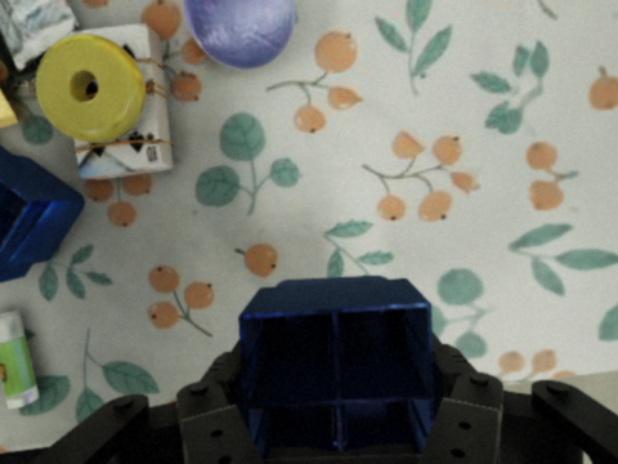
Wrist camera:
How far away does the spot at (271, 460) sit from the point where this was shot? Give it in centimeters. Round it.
It's roughly 8 centimeters from the lens.
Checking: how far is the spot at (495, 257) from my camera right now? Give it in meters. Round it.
Estimated at 0.26 meters.
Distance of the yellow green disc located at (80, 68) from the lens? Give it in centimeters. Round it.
Roughly 23 centimeters from the viewpoint.
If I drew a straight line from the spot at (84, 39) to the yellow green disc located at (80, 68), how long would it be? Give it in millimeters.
Straight line: 18 millimeters.
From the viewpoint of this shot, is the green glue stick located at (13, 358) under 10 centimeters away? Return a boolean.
false
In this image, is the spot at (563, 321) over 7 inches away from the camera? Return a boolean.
true
